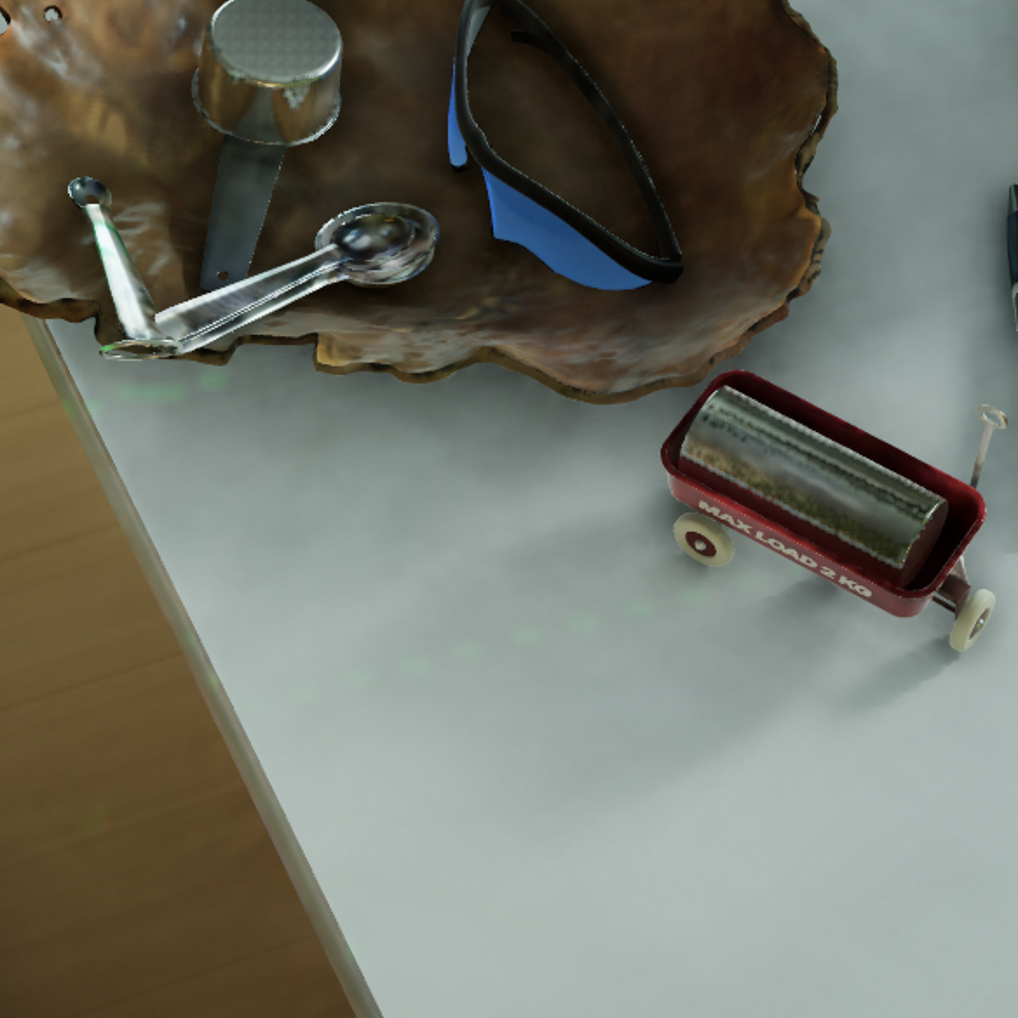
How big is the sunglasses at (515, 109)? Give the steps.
Actual size ≈ 11.4 cm
Edges: (460, 13), (619, 289)
Size in the image = √((619 − 460)² + (289 − 13)²) = 319 px
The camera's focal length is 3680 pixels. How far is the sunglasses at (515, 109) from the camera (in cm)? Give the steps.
Depth = focal length × actual size / size in the image = 3680 × 11.4 / 319 = 131.5 cm
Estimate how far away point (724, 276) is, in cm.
123.9
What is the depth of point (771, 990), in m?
1.12
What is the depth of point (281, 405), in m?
1.25
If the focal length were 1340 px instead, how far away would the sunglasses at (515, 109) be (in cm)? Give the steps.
Depth = focal length × actual size / size in the image = 1340 × 11.4 / 319 = 47.9 cm
